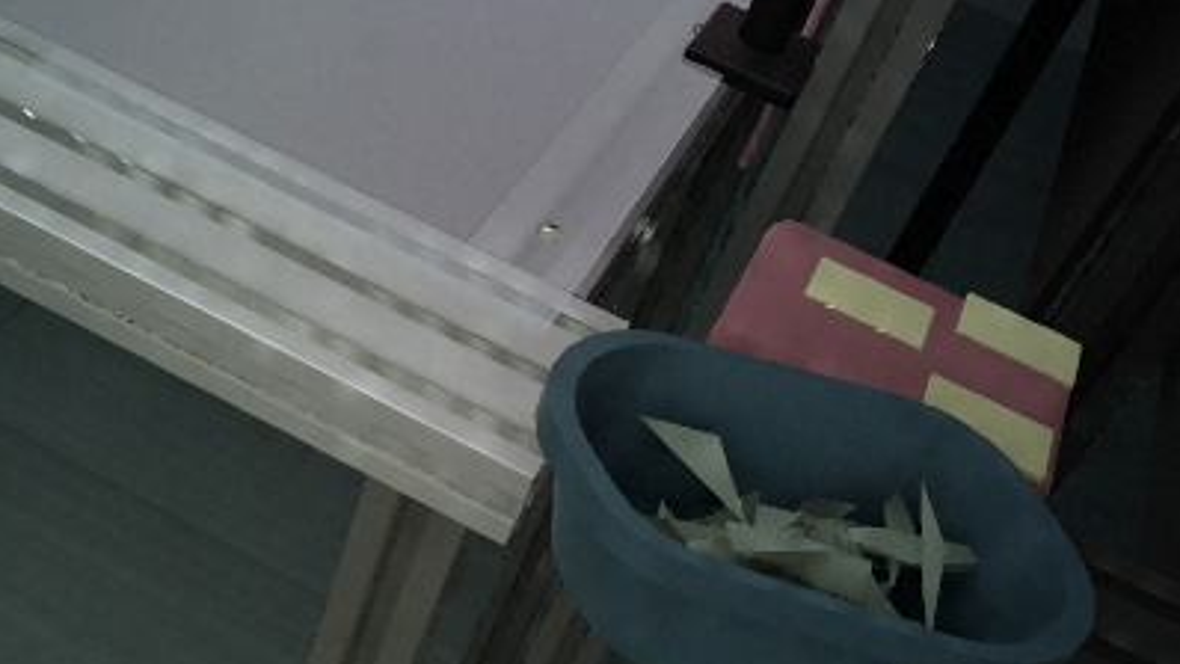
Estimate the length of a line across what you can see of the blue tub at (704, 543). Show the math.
Actual span ≈ 13.5 cm
Opposite edges: (555, 479), (1093, 623)
Span in the image = √((1093 − 555)² + (623 − 479)²) = 557 px
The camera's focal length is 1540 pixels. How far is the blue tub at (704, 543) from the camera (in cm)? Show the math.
Depth = focal length × actual span ÷ span in the image = 1540 × 13.5 ÷ 557 = 37.3 cm
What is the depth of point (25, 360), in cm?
151.1
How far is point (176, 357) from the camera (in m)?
0.47
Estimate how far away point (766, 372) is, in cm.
41.3
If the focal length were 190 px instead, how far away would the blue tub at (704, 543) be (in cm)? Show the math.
Depth = focal length × actual span ÷ span in the image = 190 × 13.5 ÷ 557 = 4.6 cm
